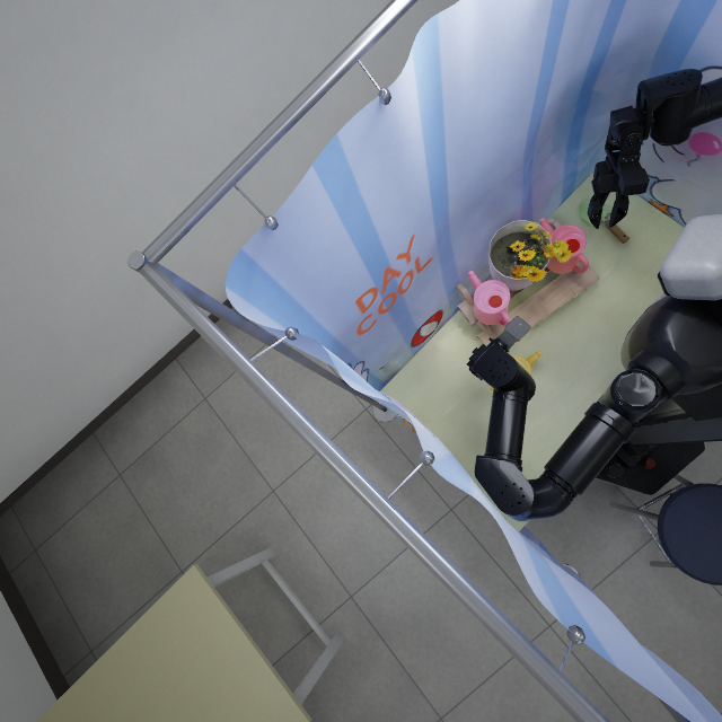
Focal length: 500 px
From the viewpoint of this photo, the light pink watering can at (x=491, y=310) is 1.38 m away.
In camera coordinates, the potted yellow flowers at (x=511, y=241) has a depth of 1.42 m.
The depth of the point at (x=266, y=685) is 1.55 m.
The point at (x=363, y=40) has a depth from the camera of 0.57 m.
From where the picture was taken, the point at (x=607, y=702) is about 1.99 m away.
